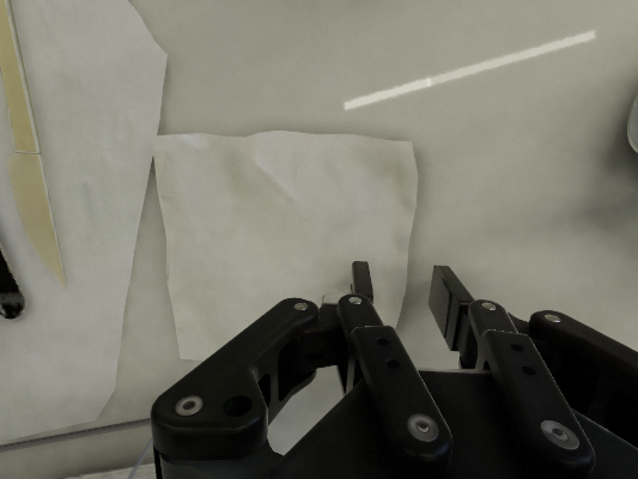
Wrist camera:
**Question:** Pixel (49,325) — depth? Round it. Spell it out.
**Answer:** Twenty centimetres

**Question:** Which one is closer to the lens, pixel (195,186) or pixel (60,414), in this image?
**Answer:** Pixel (195,186)

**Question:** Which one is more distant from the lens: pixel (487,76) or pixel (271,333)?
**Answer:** Pixel (487,76)

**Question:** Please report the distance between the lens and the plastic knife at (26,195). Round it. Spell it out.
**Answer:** Eighteen centimetres

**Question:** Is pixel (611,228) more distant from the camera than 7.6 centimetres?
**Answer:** Yes

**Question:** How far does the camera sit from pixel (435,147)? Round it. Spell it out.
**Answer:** Sixteen centimetres

